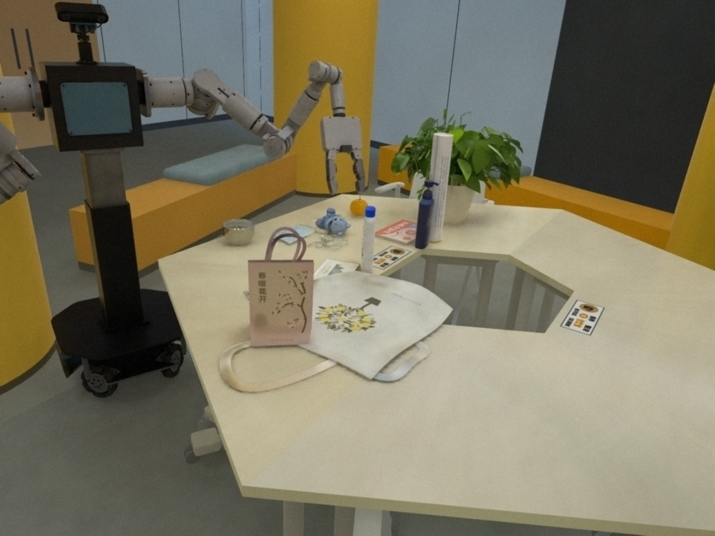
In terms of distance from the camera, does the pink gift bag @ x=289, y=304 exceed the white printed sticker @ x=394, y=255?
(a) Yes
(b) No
(b) No

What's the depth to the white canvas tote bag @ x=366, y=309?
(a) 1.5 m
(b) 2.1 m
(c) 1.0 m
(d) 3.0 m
(a) 1.5 m

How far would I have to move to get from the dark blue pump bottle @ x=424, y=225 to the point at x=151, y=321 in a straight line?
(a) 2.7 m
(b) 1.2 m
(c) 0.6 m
(b) 1.2 m

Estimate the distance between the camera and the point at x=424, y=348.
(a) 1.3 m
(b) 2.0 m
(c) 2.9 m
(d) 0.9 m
(a) 1.3 m

